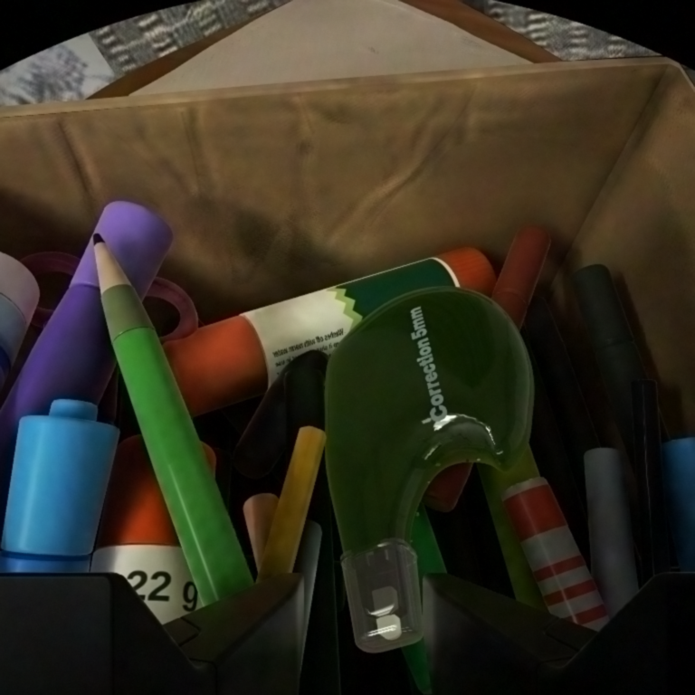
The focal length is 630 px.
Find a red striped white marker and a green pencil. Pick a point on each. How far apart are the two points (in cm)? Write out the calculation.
Red striped white marker: at (558, 552), depth: about 14.0 cm
Green pencil: at (185, 482), depth: about 11.5 cm
Offset in the image plane: about 8.0 cm
Depth offset = 14.0 - 11.5 = 2.5 cm
Total distance = sqrt(offset in the image plane^2 + depth offset^2) = sqrt(8.0^2 + 2.5^2) = 8.4 cm
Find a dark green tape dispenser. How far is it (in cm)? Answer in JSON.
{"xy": [439, 379], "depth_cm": 13.8}
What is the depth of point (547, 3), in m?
0.015
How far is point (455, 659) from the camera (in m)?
0.084
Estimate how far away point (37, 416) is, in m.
0.114
